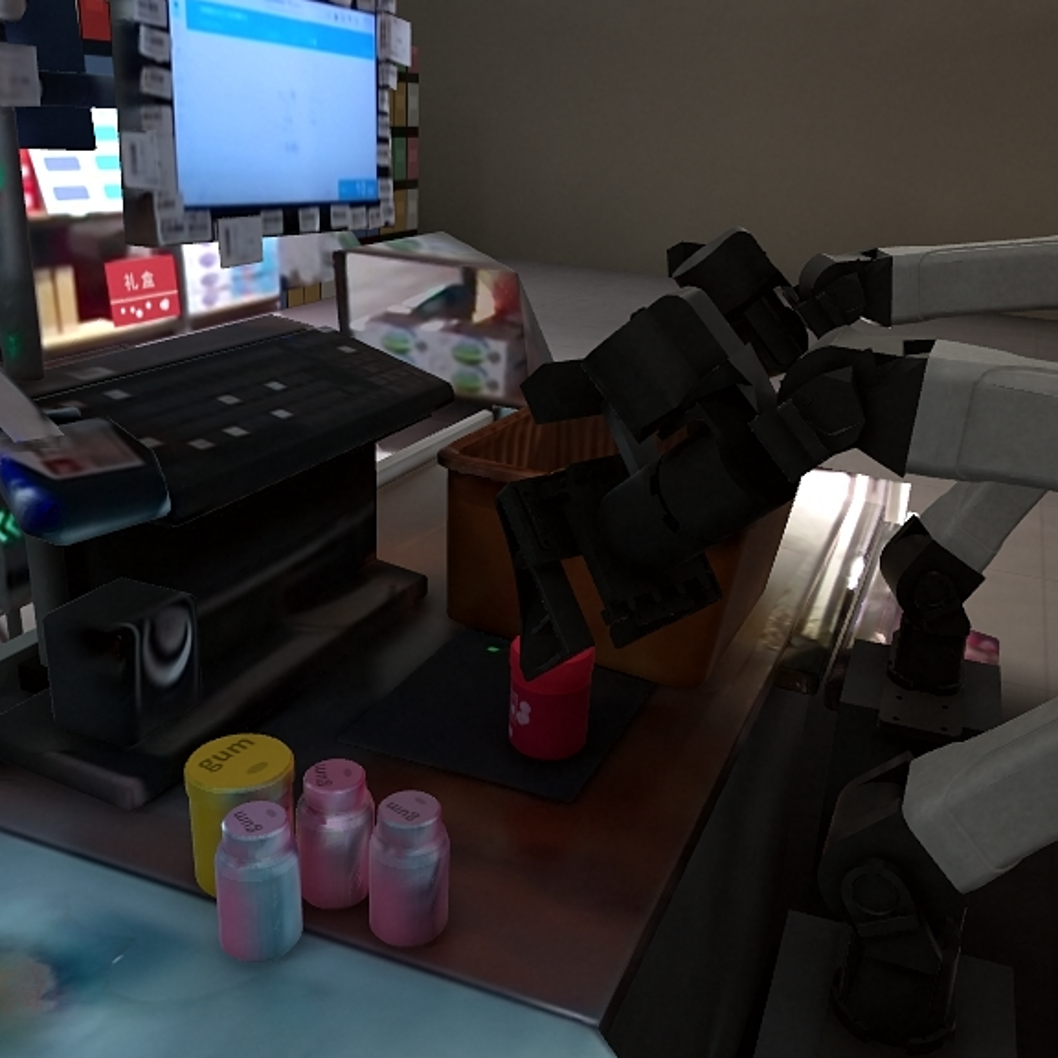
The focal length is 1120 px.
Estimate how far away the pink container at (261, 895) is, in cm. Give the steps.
Physical size ≈ 4.7 cm
Edges: (217, 900), (300, 894)
Size in the image = √((300 - 217)² + (900 - 894)²) = 83 px
Distance = focal length · physical size / size in the image = 1120 · 4.7 / 83 = 63.4 cm
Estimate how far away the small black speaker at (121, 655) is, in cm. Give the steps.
Physical size ≈ 13.1 cm
Edges: (117, 579), (128, 747)
Size in the image = √((128 - 117)² + (747 - 579)²) = 168 px
Distance = focal length · physical size / size in the image = 1120 · 13.1 / 168 = 87.3 cm
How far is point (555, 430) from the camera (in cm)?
125.6
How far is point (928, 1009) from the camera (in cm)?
61.3
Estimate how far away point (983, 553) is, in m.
0.966
